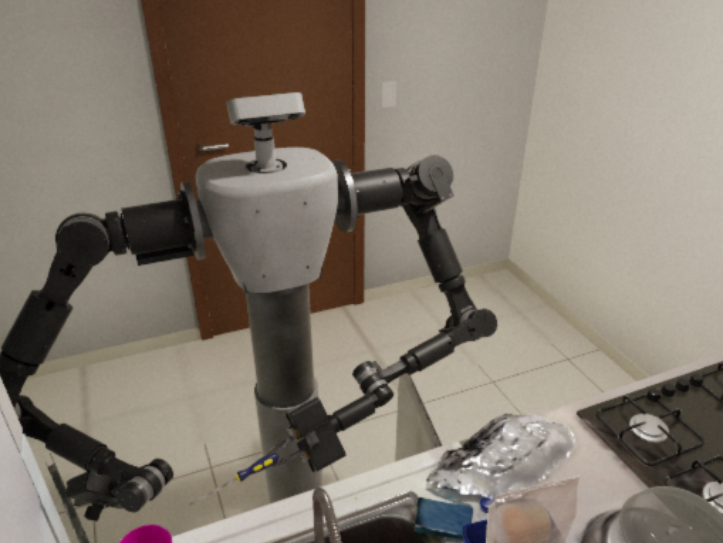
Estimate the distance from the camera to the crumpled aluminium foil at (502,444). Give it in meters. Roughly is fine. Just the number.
1.4
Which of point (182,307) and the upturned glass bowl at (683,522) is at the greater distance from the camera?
point (182,307)
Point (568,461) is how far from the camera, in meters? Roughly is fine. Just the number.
1.4
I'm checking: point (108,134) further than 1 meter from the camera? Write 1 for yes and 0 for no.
1
